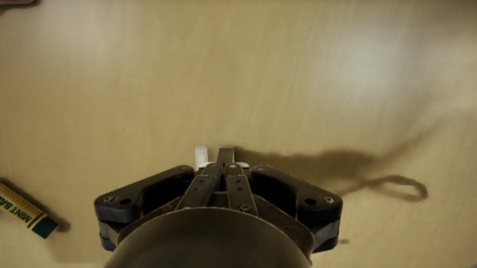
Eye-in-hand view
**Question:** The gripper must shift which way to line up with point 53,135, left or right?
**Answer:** left

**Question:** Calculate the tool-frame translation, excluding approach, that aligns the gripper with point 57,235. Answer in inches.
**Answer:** 6.5 in to the left, then 3.2 in down

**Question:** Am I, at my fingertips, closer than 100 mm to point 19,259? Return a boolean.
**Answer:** false

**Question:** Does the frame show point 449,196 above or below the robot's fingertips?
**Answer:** below

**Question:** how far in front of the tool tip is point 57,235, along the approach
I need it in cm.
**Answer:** 0.6 cm

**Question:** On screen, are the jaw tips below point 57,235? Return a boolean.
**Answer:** false

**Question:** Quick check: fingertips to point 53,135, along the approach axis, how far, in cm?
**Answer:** 0.6 cm

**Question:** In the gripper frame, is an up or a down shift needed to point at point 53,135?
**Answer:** up

